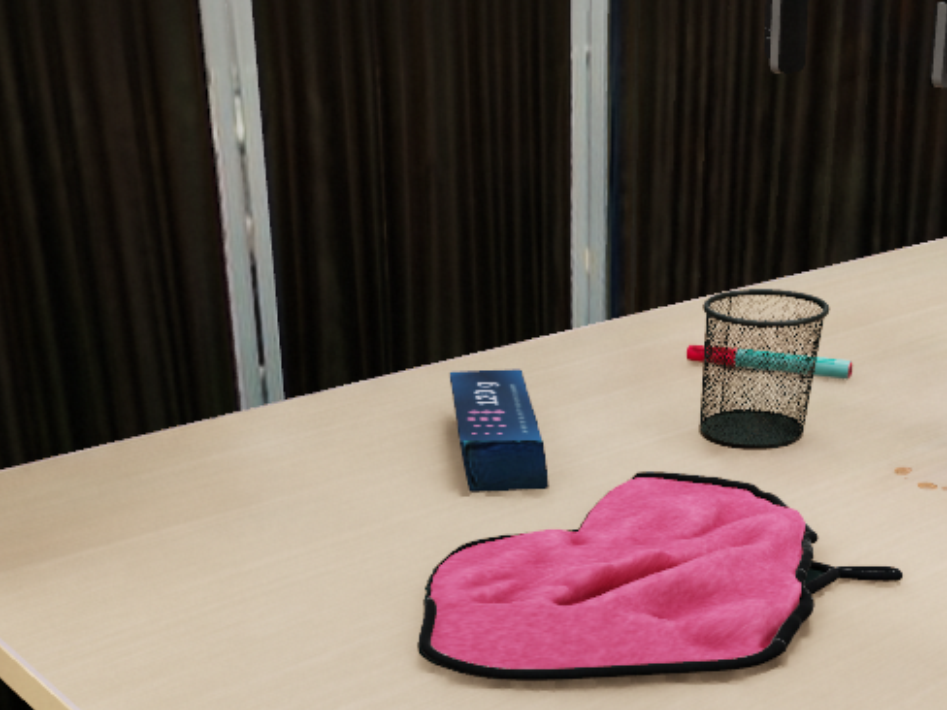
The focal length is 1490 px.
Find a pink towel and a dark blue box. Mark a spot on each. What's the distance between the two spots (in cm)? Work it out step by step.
Pink towel: pixel (720, 598), depth ≈ 85.5 cm
Dark blue box: pixel (495, 445), depth ≈ 103.2 cm
Offset in the image plane ≈ 17.3 cm
Depth offset = 103.2 − 85.5 = 17.7 cm
Total distance = √(offset in the image plane² + depth offset²) = √(17.3² + 17.7²) = 24.8 cm
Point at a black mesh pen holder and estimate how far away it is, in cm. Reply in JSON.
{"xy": [759, 425], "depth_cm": 110.3}
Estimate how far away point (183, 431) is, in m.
1.154
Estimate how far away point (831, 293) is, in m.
1.519
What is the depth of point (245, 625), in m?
0.858
